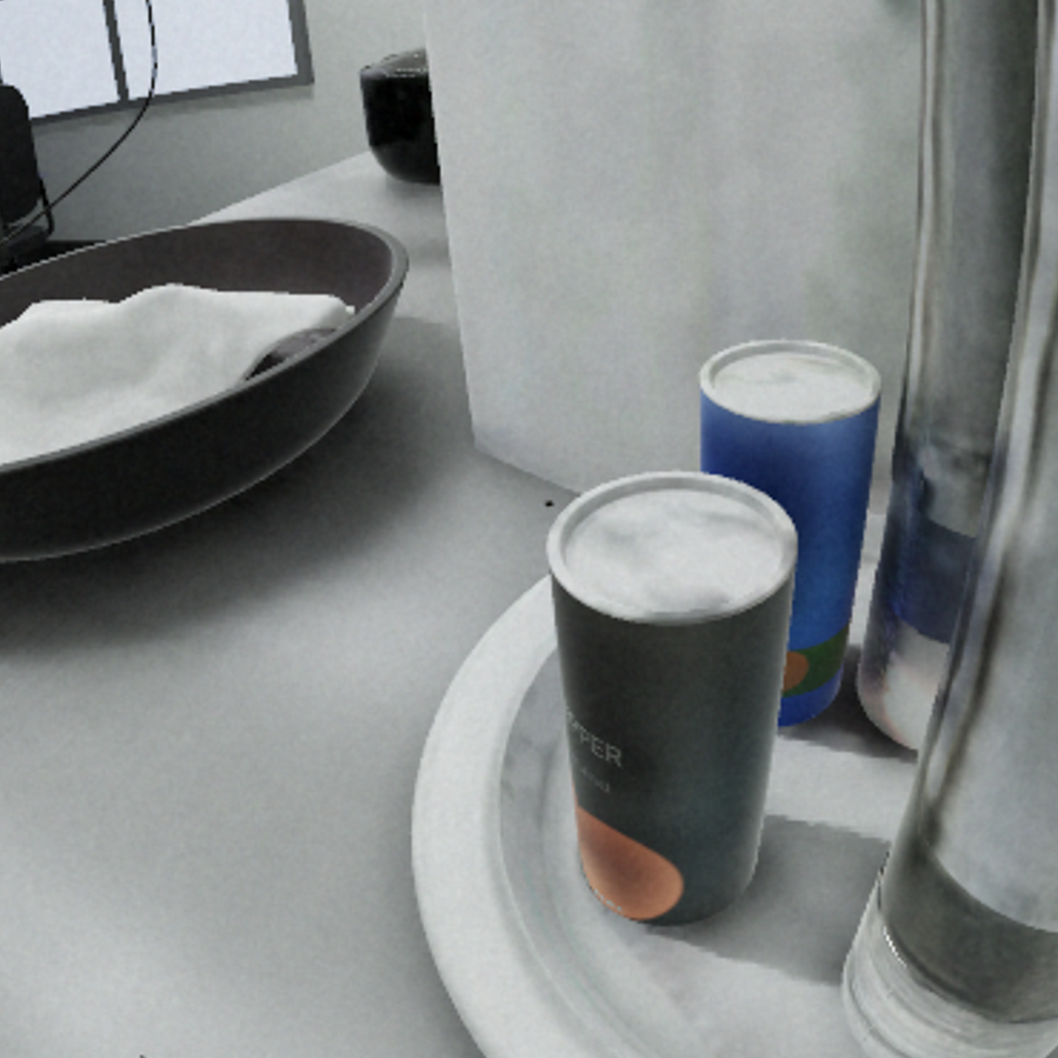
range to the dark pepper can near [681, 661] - 0.122m
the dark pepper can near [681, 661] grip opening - 0.036m
